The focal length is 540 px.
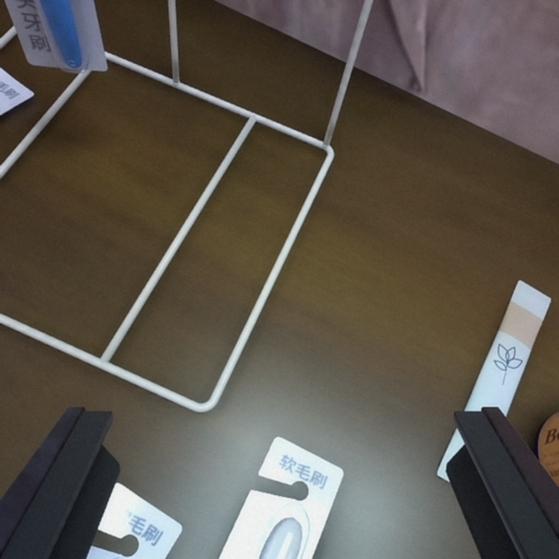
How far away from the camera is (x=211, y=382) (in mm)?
299

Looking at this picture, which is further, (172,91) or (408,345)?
(172,91)

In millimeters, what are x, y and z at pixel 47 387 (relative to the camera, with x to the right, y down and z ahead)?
(-124, 58, 287)

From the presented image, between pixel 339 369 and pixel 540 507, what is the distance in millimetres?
203

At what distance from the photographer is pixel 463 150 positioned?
0.404 meters

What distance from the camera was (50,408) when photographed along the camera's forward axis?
11.10 inches

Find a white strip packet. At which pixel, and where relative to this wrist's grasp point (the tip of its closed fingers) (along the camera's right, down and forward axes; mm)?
(494,387), offset (125, 26, 152)

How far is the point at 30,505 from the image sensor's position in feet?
0.365

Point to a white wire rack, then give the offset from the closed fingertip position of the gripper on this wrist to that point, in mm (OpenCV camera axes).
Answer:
[175,244], offset (-65, -59, 168)

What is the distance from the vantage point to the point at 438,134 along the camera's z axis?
0.408 metres

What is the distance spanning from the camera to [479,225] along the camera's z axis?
37.3 centimetres

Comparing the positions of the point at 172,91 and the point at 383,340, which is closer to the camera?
the point at 383,340

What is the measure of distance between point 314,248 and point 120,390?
0.147 metres

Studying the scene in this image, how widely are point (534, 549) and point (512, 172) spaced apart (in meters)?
0.349

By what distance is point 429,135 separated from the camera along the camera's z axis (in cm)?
40.6

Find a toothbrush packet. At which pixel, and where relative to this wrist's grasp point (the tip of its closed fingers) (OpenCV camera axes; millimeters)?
(266, 528), offset (-7, 84, 100)

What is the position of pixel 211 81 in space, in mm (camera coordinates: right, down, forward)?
(-51, -148, 402)

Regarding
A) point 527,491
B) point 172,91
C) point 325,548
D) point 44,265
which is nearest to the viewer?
point 527,491

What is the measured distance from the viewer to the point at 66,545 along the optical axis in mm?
118

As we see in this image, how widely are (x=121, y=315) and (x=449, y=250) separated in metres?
0.215
